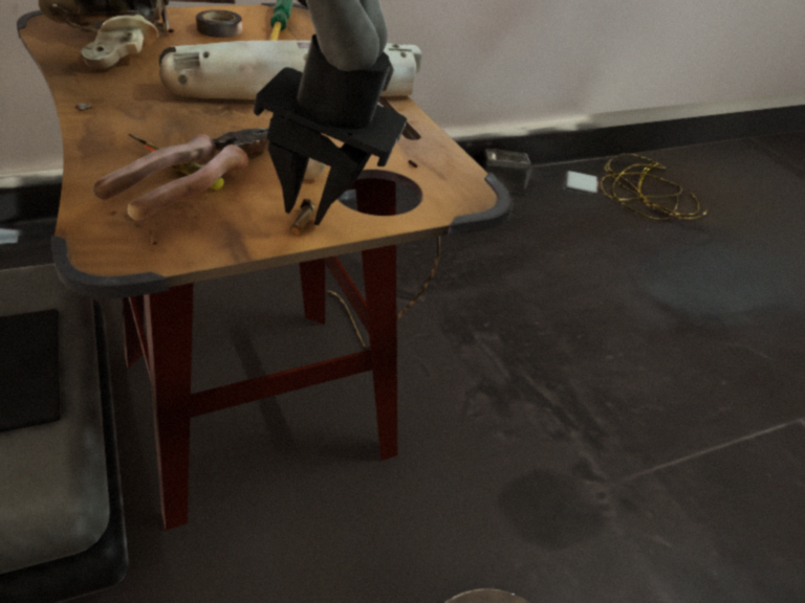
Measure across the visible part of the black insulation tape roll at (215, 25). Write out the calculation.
Real size ~ 5.7 cm
Edges: (196, 23), (242, 23)
Size in the image = 242 - 196 = 46 px
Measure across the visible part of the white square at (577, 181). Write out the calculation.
Real size ~ 8.1 cm
Edges: (565, 179), (596, 185)
Size in the image = sqrt((596 - 565)**2 + (185 - 179)**2) = 32 px
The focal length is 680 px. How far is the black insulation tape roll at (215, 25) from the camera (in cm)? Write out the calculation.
Distance = focal length * real size / size in the image = 680 * 5.7 / 46 = 84.3 cm
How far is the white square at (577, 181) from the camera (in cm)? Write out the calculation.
Distance = focal length * real size / size in the image = 680 * 8.1 / 32 = 172.1 cm
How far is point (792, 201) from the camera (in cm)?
180.6
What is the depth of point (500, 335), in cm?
126.4
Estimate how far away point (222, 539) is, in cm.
89.2
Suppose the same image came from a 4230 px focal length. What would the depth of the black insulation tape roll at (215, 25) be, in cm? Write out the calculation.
Distance = focal length * real size / size in the image = 4230 * 5.7 / 46 = 524.2 cm
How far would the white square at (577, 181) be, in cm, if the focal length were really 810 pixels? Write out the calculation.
Distance = focal length * real size / size in the image = 810 * 8.1 / 32 = 205.0 cm
